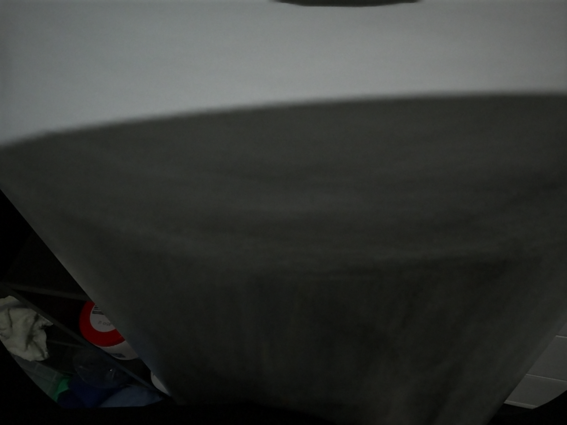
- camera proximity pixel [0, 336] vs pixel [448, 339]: pixel [448, 339]
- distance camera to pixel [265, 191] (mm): 21
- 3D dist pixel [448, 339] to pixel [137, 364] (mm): 923
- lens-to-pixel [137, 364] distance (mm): 851
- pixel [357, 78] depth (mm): 23
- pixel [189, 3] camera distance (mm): 27
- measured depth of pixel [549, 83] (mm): 22
